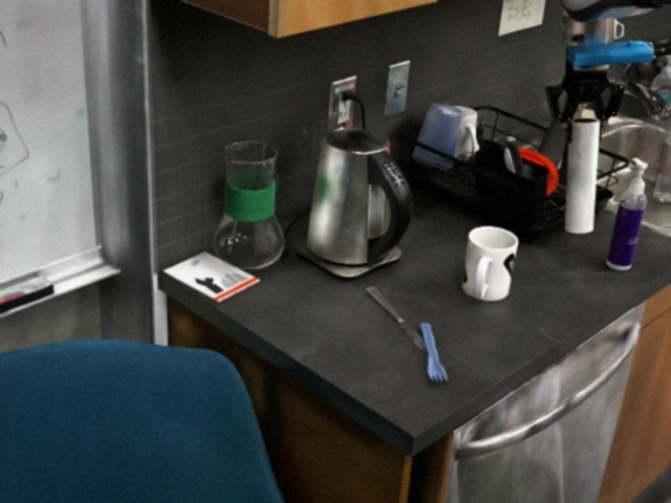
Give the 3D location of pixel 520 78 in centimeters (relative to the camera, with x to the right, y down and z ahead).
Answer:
(45.3, -42.5, 238.9)

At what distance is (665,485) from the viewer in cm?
261.9

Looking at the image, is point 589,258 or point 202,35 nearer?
point 202,35

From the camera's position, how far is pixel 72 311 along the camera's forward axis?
187.2 cm

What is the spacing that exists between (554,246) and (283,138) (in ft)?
1.881

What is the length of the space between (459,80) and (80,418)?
1120mm

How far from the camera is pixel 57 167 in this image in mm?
1695

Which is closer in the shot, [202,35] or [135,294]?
[202,35]

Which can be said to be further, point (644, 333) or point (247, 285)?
point (644, 333)

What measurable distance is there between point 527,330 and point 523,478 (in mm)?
279

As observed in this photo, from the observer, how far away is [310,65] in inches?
72.27

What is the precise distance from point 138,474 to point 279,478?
0.808 ft

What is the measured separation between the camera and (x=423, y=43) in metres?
2.057

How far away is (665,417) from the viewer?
2.311 meters

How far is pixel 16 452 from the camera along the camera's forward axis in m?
1.651

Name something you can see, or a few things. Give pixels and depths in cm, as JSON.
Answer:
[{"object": "whiteboard eraser", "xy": [15, 296], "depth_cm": 167.0}, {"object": "silver knife", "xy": [379, 299], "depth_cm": 170.5}, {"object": "black dish rack", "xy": [408, 139], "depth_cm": 204.8}, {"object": "silver electric kettle", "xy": [344, 170], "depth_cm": 169.7}, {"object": "white hollow cylinder", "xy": [581, 150], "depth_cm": 173.6}, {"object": "paper leaflet", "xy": [224, 277], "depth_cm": 174.0}]

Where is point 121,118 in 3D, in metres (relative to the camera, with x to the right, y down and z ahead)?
(-0.362, -0.224, 1.647)

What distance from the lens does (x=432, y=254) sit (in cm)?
187.1
